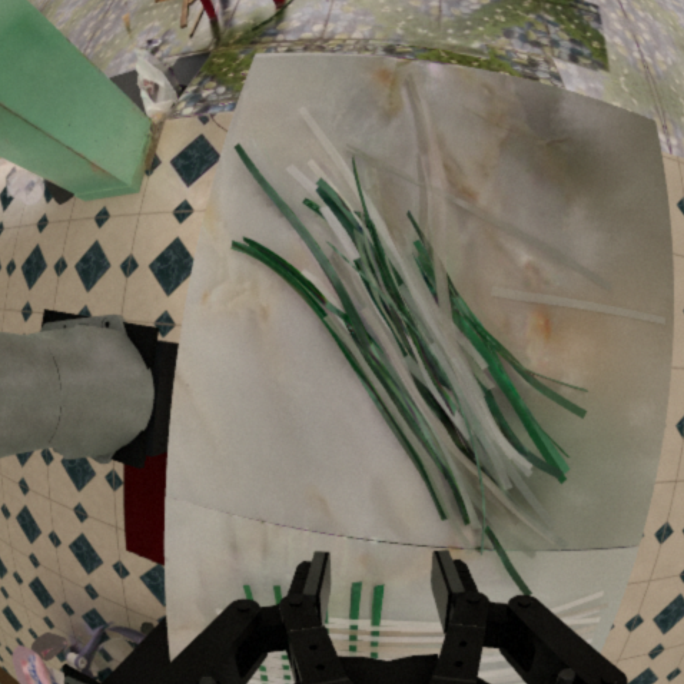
- camera range to the spot at column 326, row 680: 0.080 metres
- distance from camera to the spot at column 481, row 325: 0.407 metres
- 3D distance between the translucent plastic strip at pixel column 347, row 338 and the translucent grey strip at pixel column 523, row 510: 0.264 metres
- the white strip at pixel column 603, row 308 minus the spot at column 441, row 558 depth: 0.239 metres
